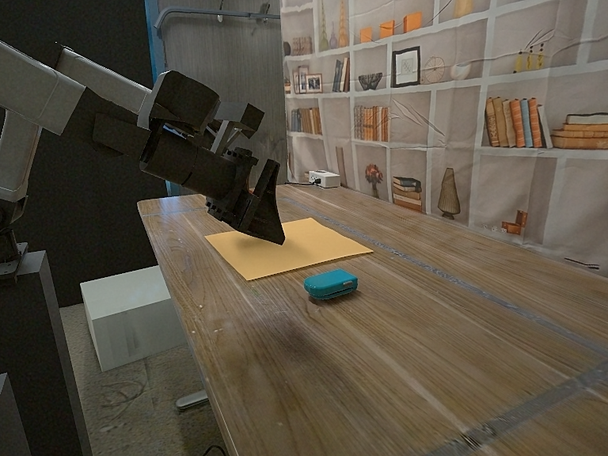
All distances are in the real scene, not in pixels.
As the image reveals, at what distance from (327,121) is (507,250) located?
2.833 feet

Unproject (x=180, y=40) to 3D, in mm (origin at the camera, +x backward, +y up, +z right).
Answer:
(-2388, 1124, -739)

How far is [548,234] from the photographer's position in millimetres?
842

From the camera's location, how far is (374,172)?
1.334 metres

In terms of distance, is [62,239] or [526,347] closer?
[526,347]

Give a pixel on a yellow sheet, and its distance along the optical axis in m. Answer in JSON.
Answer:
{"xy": [242, 256], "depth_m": 0.869}

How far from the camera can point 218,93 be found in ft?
8.430

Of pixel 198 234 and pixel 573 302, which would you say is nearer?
pixel 573 302

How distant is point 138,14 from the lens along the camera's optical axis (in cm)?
220.7

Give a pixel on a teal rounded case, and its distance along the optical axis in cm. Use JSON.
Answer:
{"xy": [321, 290], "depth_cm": 65.3}

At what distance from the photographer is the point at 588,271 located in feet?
2.516

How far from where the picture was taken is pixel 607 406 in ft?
1.427

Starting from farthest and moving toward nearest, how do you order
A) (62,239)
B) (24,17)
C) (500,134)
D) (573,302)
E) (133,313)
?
(62,239) > (24,17) > (133,313) > (500,134) > (573,302)

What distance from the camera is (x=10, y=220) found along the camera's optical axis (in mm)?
795

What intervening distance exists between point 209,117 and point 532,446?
49.8cm

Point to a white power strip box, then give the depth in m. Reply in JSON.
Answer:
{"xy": [320, 177], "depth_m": 1.539}

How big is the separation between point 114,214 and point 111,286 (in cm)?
54.8

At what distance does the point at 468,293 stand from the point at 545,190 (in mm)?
329

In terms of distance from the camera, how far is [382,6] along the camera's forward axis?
115.9 centimetres

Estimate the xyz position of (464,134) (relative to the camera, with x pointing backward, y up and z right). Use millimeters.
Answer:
(-992, 232, 400)
